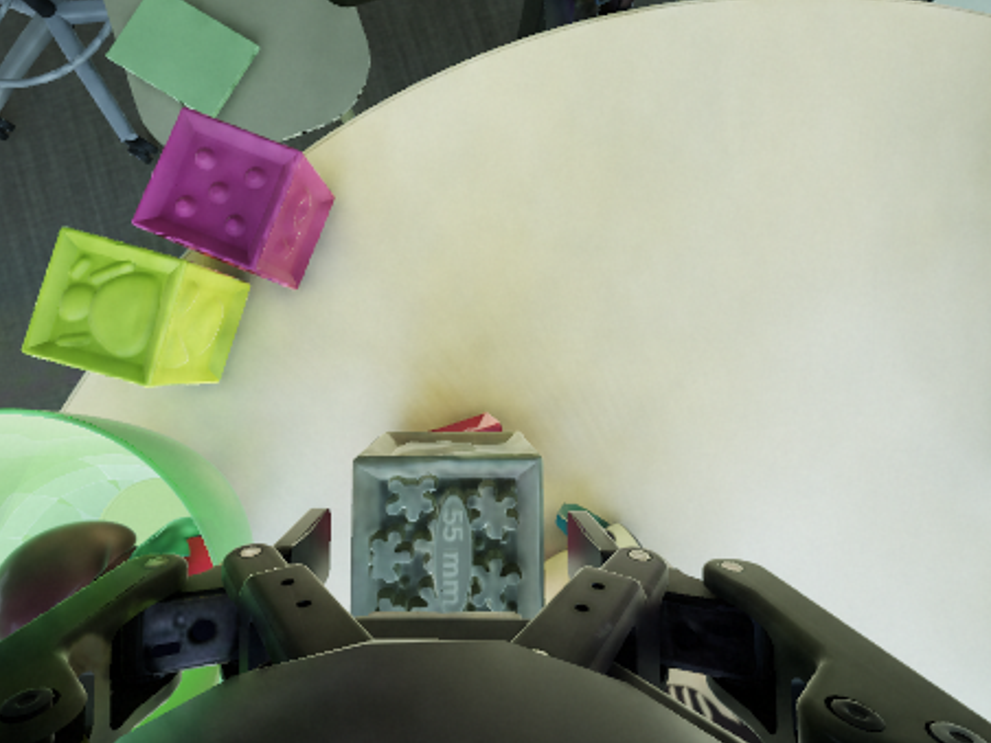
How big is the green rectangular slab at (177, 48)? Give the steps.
True size ~ 24.5 cm
Edge pixels: (130, 19), (236, 84)
Size in pixels = sqrt((236 - 130)**2 + (84 - 19)**2) = 124 px
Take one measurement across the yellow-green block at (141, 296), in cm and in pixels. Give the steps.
True size ~ 5.3 cm
Edge pixels: (119, 378), (154, 252)
Size in pixels = sqrt((154 - 119)**2 + (378 - 252)**2) = 131 px
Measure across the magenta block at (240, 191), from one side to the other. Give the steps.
True size ~ 5.5 cm
Edge pixels: (214, 258), (262, 136)
Size in pixels = sqrt((262 - 214)**2 + (258 - 136)**2) = 131 px
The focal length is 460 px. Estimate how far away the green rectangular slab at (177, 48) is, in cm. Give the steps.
Depth = focal length * true size / size in pixels = 460 * 24.5 / 124 = 90.9 cm
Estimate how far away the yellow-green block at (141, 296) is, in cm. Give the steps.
Depth = focal length * true size / size in pixels = 460 * 5.3 / 131 = 18.6 cm
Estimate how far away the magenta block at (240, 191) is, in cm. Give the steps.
Depth = focal length * true size / size in pixels = 460 * 5.5 / 131 = 19.3 cm
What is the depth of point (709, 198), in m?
0.248
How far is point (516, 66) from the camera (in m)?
0.252
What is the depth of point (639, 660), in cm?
8.5
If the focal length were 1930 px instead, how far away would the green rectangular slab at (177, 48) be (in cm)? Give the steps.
Depth = focal length * true size / size in pixels = 1930 * 24.5 / 124 = 381.3 cm
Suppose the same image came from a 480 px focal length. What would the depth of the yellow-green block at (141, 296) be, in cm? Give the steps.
Depth = focal length * true size / size in pixels = 480 * 5.3 / 131 = 19.4 cm
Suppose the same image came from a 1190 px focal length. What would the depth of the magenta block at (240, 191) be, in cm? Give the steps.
Depth = focal length * true size / size in pixels = 1190 * 5.5 / 131 = 50.0 cm
